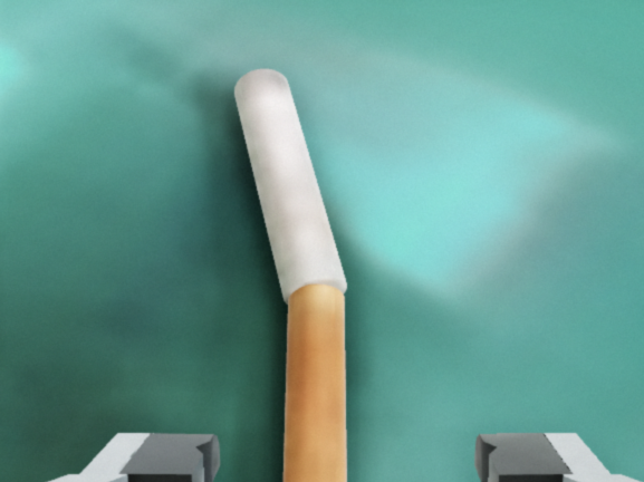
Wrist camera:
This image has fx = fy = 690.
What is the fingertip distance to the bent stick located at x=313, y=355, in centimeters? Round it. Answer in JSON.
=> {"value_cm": 3}
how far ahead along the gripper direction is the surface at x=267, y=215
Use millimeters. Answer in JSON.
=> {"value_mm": 50}
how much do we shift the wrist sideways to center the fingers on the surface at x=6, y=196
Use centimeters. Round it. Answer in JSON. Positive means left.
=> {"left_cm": 8}
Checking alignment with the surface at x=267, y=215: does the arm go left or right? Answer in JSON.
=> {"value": "left"}
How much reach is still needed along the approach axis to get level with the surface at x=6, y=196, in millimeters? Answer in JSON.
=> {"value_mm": 64}
